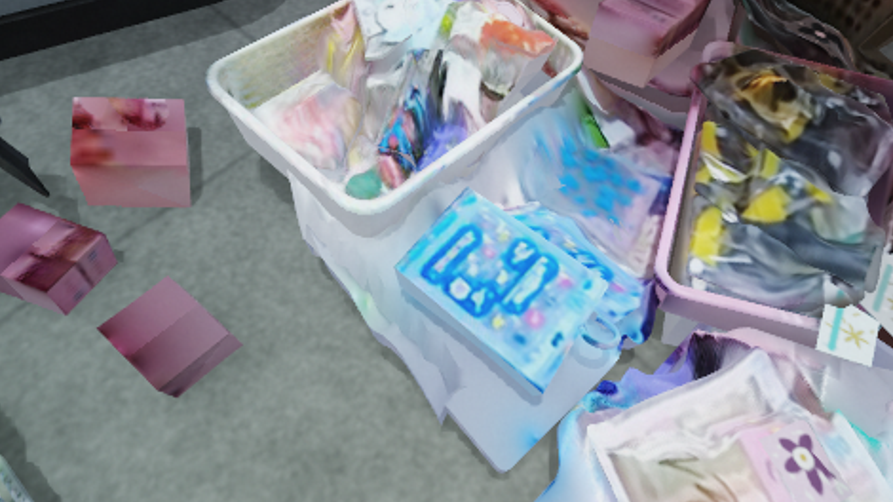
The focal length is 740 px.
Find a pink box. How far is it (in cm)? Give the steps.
Location: (14, 263)
Endpoints: (23, 300), (54, 215)
Size in pixels = √((54 - 23)² + (300 - 215)²) = 90 px
Actual size ≈ 7.6 cm
Depth = focal length · actual size / size in pixels = 740 · 7.6 / 90 = 62.5 cm
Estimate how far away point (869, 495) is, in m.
0.532
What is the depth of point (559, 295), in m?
0.526
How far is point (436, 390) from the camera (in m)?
0.546
